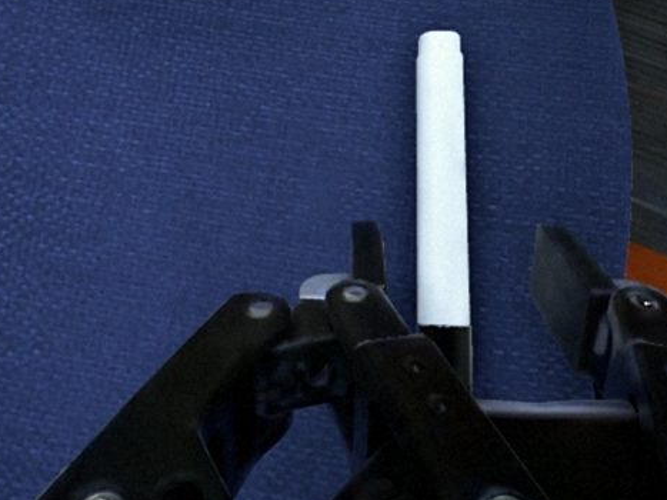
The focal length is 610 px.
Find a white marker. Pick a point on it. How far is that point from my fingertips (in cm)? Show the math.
Where the fingertips would meet: pixel (453, 251), depth: about 16.8 cm
White marker: pixel (432, 279), depth: about 20.5 cm
Ahead = object depth - fingertip depth = 20.5 - 16.8 = 3.7 cm
Right of the fingertips: about 0.1 cm
Down from the fingertips: about 1.4 cm
Straight-line distance = sqrt(ahead^2 + right^2 + down^2) = sqrt(3.7^2 + 0.1^2 + 1.4^2) = 4.0 cm
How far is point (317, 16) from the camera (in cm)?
24.3
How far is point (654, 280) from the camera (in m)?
0.934
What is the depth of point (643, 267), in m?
0.938
